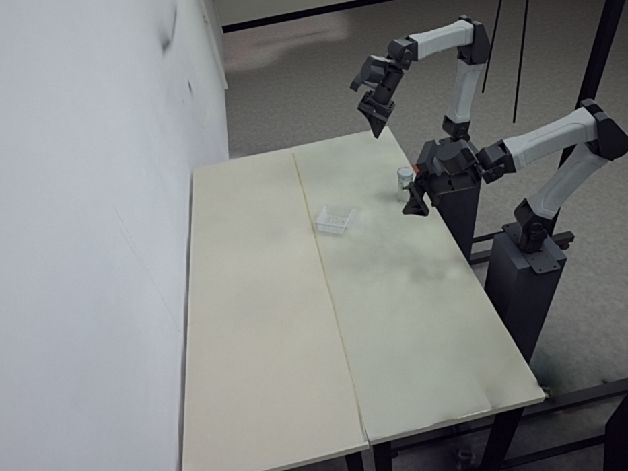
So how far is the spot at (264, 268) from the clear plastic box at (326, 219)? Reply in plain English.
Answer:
Around 0.28 m.
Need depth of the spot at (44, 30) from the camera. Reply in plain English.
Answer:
It's 0.86 m away.
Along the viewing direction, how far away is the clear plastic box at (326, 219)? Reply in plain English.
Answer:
1.51 m.
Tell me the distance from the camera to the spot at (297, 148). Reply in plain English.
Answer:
1.86 m, roughly.
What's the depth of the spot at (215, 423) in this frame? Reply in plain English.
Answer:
Roughly 1.05 m.
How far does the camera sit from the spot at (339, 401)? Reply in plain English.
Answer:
It's about 1.05 m away.
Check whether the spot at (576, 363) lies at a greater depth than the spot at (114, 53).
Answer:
Yes
